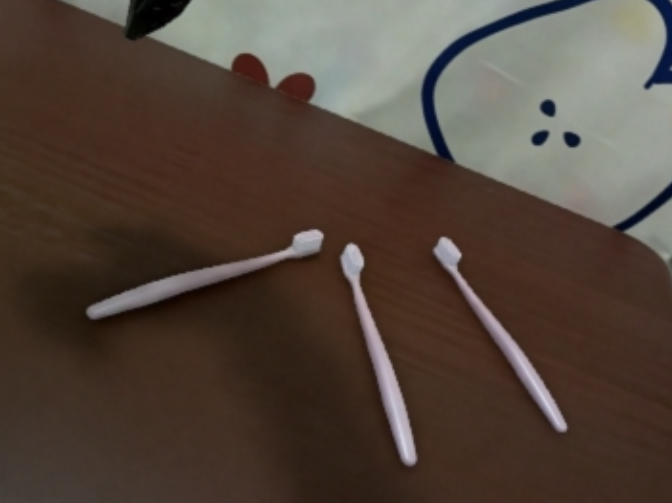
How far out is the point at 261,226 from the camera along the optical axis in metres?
0.570

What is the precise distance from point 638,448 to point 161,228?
35.9 cm

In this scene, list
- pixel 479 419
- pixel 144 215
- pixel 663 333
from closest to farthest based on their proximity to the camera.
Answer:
1. pixel 479 419
2. pixel 144 215
3. pixel 663 333

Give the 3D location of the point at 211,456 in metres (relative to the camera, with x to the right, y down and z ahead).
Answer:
(-0.065, 0.107, 0.394)

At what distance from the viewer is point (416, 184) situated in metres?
0.701

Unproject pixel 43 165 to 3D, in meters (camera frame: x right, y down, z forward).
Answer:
(-0.210, -0.062, 0.544)

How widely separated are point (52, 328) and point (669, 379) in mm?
449

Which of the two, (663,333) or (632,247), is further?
(632,247)

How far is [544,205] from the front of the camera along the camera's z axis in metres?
0.753

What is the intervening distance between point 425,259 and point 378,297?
7.8 centimetres

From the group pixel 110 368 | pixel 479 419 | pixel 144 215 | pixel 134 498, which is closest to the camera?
pixel 134 498

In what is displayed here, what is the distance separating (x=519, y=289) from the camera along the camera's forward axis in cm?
61.5

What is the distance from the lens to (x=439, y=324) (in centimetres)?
54.4

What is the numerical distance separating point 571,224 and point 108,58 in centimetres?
47.0

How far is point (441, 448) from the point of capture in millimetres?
449

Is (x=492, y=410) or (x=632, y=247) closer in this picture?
(x=492, y=410)

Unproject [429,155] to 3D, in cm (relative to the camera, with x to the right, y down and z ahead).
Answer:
(9.5, -9.7, 75.8)

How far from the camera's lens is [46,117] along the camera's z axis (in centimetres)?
59.4

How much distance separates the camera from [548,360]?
1.809 feet

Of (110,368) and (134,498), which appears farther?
(110,368)

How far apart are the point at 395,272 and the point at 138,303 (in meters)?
0.205

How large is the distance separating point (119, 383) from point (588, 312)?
38.8 centimetres

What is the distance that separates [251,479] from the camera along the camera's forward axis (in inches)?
15.37
